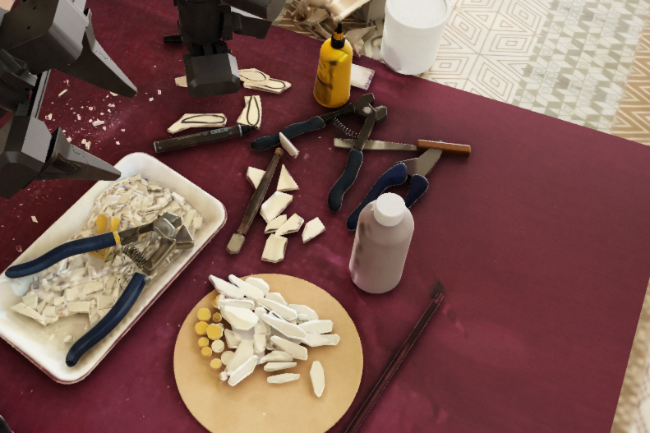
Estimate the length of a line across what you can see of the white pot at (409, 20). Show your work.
Physical size ≈ 7.7 cm
Opposite edges: (383, 33), (441, 38)
Size in the image = √((441 − 383)² + (38 − 33)²) = 58 px
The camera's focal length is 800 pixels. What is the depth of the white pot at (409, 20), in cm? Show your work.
Distance = focal length × physical size / size in the image = 800 × 7.7 / 58 = 106.2 cm
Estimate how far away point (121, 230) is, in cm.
94.1
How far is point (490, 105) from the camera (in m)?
1.074
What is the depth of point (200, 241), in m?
0.931
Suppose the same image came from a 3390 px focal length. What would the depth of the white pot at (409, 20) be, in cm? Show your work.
Distance = focal length × physical size / size in the image = 3390 × 7.7 / 58 = 450.1 cm
